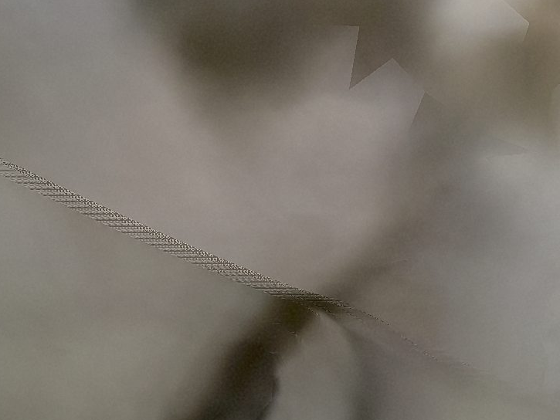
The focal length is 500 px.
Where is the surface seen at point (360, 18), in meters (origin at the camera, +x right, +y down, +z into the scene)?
(0.004, -0.009, 0.024)

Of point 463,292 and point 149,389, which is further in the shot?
point 149,389

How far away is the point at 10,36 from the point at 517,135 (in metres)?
0.03

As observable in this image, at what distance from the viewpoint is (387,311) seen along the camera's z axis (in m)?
0.04

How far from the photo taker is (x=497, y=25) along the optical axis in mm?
26

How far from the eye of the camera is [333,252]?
0.104 feet

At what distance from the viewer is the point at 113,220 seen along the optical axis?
39 mm

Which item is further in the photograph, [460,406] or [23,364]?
[23,364]

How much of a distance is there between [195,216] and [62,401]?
0.04m

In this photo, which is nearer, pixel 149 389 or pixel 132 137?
pixel 132 137

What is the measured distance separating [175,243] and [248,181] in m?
0.01

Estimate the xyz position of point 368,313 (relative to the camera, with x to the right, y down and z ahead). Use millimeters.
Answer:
(7, 8, 37)

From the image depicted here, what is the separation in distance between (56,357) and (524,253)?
0.05 metres

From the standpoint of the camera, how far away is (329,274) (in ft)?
0.11

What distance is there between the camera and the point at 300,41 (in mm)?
24

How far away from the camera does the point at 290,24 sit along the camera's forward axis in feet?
0.08

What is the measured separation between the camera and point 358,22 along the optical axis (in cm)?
2.4

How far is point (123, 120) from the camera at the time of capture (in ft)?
0.09

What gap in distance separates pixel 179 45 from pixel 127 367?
0.04 meters

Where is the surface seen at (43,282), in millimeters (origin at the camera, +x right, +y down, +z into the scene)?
(-25, 8, 53)
